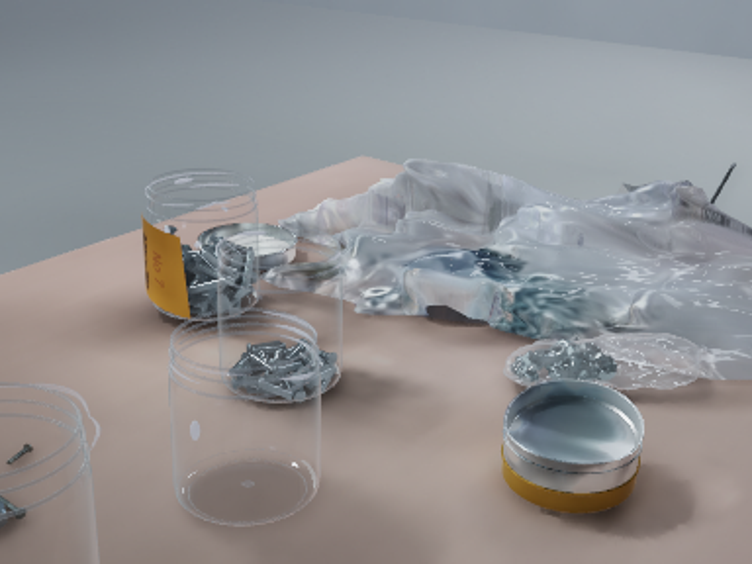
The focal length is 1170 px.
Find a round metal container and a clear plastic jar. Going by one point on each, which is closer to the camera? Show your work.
Round metal container: at (586, 414), depth ≈ 71.5 cm
Clear plastic jar: at (226, 431), depth ≈ 60.9 cm
Comparison: 60.9 < 71.5
Closer: clear plastic jar
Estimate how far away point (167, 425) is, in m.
0.73
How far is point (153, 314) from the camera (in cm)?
88.8
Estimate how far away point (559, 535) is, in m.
0.65
